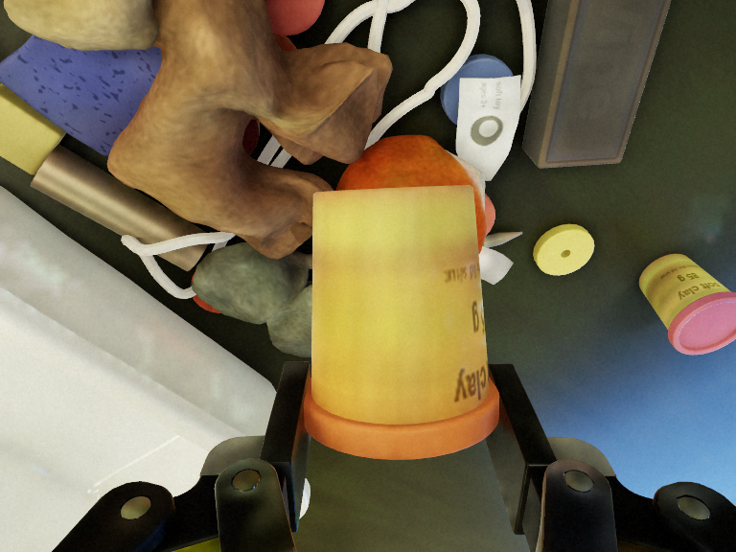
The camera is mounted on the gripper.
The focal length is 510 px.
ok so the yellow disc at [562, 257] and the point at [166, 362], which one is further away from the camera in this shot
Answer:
yellow disc at [562, 257]
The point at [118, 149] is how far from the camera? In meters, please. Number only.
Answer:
0.225
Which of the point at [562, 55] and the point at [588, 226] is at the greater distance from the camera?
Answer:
point at [588, 226]
